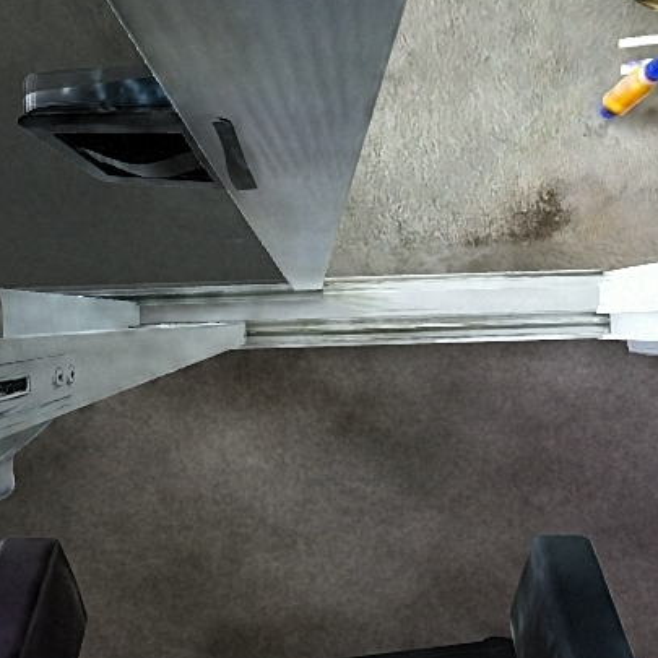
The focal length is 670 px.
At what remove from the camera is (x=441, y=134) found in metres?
1.347

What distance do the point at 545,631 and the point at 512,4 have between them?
1.485m

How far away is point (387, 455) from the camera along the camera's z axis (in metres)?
1.257

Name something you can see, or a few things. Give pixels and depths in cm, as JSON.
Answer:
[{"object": "orange cylindrical container", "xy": [616, 99], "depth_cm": 128.0}]

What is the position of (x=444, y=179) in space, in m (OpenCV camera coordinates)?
(0.232, -0.301, 1.347)

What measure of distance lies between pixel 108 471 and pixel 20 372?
1.052 m

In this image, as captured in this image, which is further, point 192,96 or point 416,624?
point 416,624

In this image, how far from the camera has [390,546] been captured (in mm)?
1261

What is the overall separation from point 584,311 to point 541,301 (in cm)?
8.3

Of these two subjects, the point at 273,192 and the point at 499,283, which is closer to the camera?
the point at 273,192

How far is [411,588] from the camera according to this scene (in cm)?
126.3

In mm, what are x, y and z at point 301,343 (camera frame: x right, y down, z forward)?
(-51, 26, 1222)

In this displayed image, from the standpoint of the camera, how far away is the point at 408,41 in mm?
1348

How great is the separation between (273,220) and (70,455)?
1.047m

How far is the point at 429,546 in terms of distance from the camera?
1262mm

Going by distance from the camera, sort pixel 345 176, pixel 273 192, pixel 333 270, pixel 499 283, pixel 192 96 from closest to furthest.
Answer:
1. pixel 192 96
2. pixel 345 176
3. pixel 273 192
4. pixel 499 283
5. pixel 333 270

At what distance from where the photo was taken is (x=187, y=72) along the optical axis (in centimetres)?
14.0

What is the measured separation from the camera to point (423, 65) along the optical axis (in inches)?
53.08
